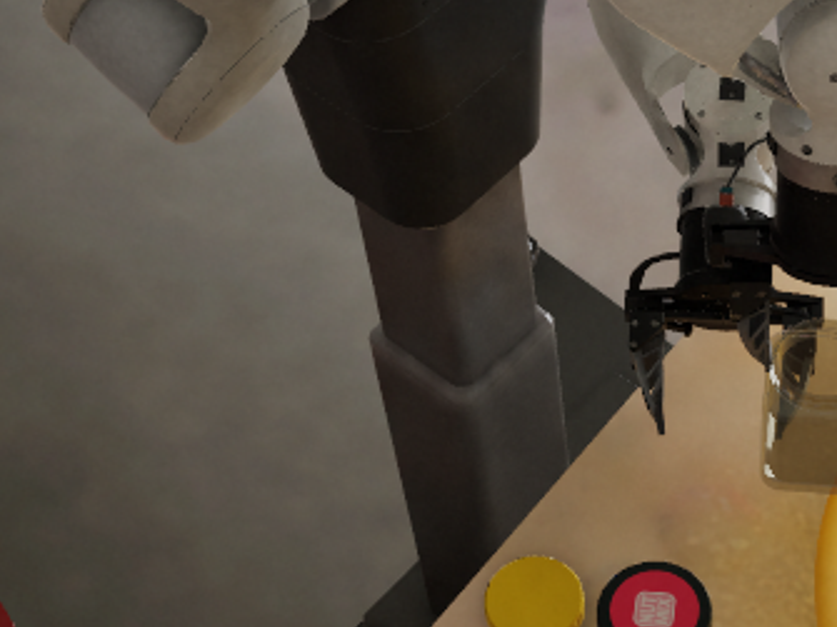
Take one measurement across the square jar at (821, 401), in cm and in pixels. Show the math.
True size ≈ 11.3 cm
Edge pixels: (814, 491), (828, 319)
Size in the image = √((828 - 814)² + (491 - 319)²) = 173 px
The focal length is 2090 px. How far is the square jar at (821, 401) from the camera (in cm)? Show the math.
Depth = focal length × true size / size in the image = 2090 × 11.3 / 173 = 136.5 cm
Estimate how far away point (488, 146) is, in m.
1.507
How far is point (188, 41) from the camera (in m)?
1.167
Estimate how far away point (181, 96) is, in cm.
117.0
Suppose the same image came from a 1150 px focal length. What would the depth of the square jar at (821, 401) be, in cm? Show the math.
Depth = focal length × true size / size in the image = 1150 × 11.3 / 173 = 75.1 cm
